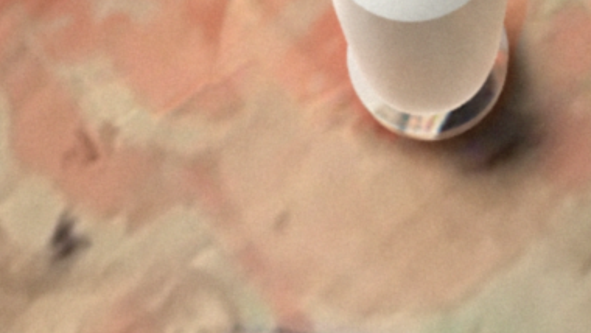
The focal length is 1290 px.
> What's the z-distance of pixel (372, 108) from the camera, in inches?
9.1
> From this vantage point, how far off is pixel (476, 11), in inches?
6.5
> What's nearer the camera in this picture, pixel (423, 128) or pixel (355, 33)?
pixel (355, 33)
